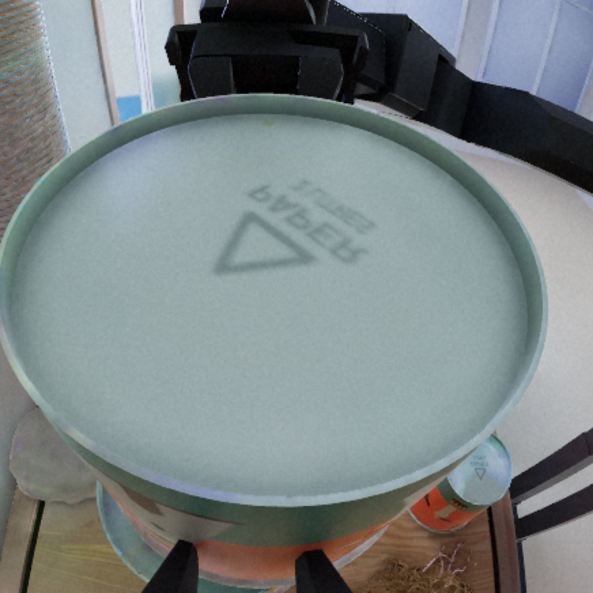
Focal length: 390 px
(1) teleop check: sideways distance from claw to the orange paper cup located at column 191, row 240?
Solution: Left by 0.012 metres.
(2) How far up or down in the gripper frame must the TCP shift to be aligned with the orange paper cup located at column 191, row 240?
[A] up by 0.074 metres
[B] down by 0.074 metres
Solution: A
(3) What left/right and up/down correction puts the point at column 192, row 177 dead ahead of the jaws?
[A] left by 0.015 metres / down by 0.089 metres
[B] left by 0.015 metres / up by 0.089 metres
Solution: B
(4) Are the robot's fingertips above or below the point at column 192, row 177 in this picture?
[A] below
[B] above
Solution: A
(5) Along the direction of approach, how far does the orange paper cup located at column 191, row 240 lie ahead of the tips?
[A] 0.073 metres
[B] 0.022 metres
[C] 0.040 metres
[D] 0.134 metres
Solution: B
